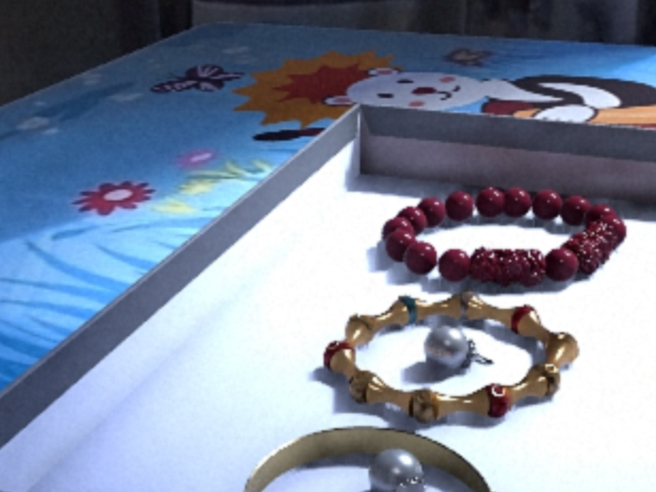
camera-to-gold bangle at pixel x=365, y=441 distance (cm)	29.9
the spot at x=152, y=458 range from camera (cm)	30.0
measured depth of the gold bracelet at pixel x=365, y=333 (cm)	35.5
true distance the pearl pendant at pixel x=446, y=348 to the dark red bead bracelet at pixel x=429, y=214 (cm)	11.3
Euclidean distance the gold bracelet at pixel x=365, y=333 to the gold bangle at pixel x=365, y=441 (cm)	6.1
estimated 3D distance, the spot at x=625, y=130 to the spot at x=388, y=277 (cm)	12.4
d(the spot at x=152, y=458, the spot at x=501, y=186) (cm)	23.8
sensor-to-spot at x=388, y=277 distance (cm)	40.5
